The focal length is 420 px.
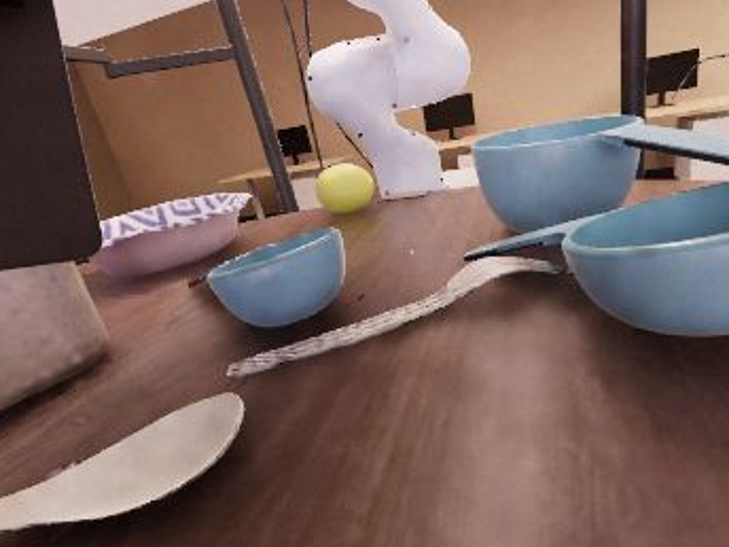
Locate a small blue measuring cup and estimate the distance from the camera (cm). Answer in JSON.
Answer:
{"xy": [295, 291], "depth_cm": 17.6}

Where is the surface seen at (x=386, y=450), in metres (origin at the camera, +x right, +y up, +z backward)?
(0.007, -0.048, -0.114)

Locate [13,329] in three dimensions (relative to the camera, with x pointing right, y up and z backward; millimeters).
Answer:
(-137, -22, -185)

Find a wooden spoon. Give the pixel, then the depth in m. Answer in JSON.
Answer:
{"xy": [149, 475], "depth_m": 0.127}

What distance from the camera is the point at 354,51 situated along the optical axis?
0.599 metres

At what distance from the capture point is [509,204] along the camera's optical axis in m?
0.217

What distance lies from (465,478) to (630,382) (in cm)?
5.7

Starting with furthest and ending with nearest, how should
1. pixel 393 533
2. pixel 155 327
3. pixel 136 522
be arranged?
pixel 155 327
pixel 136 522
pixel 393 533

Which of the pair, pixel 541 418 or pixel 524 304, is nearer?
pixel 541 418

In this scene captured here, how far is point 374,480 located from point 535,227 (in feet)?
0.536

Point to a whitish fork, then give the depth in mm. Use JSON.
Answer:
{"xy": [295, 353], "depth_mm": 169}

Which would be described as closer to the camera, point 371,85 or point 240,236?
point 240,236

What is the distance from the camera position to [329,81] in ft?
1.983

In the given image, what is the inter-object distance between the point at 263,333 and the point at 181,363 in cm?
3.5

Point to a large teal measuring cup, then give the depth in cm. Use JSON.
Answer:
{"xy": [571, 164], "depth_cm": 18.8}

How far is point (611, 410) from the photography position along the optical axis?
0.344ft

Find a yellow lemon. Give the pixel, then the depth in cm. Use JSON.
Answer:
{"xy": [350, 193], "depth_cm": 38.2}

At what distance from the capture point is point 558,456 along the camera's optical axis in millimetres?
97

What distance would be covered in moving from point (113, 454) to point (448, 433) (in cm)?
9.8

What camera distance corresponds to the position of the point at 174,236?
0.327 metres

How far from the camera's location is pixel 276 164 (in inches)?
44.77

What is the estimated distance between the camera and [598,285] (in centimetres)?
11.8
